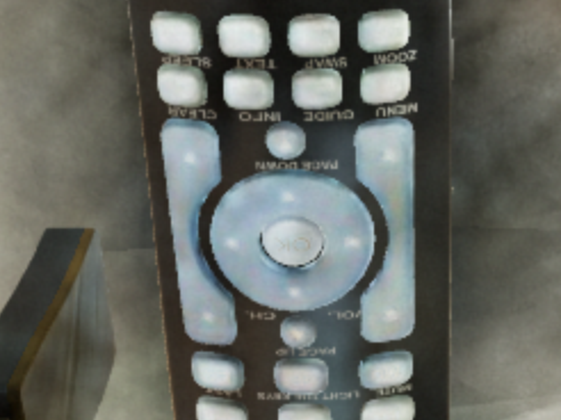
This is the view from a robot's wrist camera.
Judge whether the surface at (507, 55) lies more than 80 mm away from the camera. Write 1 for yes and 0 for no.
1
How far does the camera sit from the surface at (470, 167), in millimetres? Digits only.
209
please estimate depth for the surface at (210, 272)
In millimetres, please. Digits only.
196
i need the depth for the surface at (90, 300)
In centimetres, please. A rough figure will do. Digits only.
16
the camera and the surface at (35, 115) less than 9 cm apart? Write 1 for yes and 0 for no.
0
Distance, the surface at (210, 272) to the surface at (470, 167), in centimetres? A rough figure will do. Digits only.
5
